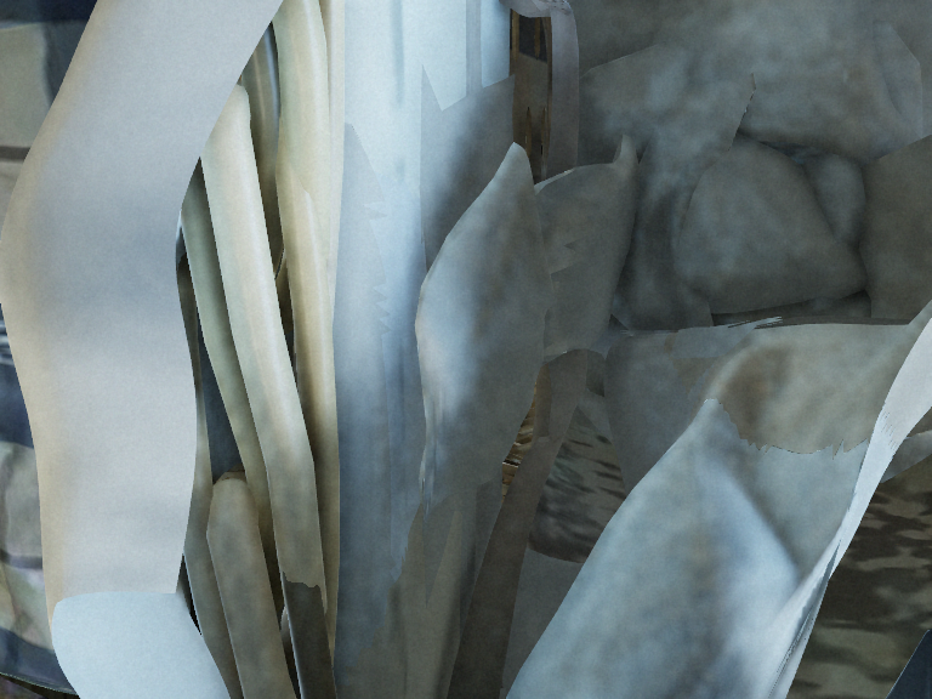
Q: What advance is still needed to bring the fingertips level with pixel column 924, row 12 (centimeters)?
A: 25.3cm in the pointing direction.
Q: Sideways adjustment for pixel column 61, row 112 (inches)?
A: 1.1in to the left, roughly.
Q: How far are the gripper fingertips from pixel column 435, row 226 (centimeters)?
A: approx 7.9cm
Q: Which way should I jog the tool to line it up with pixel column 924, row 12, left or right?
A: Pixel column 924, row 12? right.
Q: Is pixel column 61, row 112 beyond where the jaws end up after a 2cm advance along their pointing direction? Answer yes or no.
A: No
